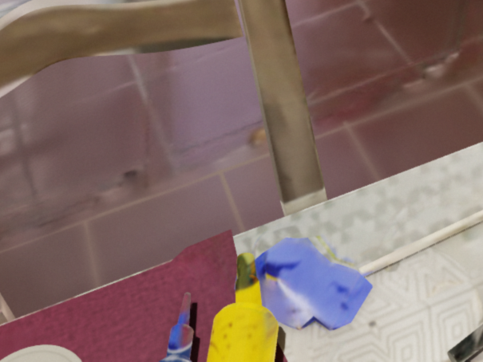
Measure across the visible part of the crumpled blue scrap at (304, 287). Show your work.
Physical size ~ 8.2 cm
Endpoints: (281, 323), (325, 257)
Apparent size = sqrt((325 - 281)**2 + (323 - 257)**2) = 79 px
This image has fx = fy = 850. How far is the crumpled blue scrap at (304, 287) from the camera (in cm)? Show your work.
Distance from the camera = focal length * physical size / apparent size = 850 * 8.2 / 79 = 88.2 cm
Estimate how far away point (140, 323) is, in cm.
85.6
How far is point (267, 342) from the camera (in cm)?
76.9
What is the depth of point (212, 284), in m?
0.882
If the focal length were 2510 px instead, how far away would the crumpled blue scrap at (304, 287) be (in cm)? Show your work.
Distance from the camera = focal length * physical size / apparent size = 2510 * 8.2 / 79 = 260.5 cm
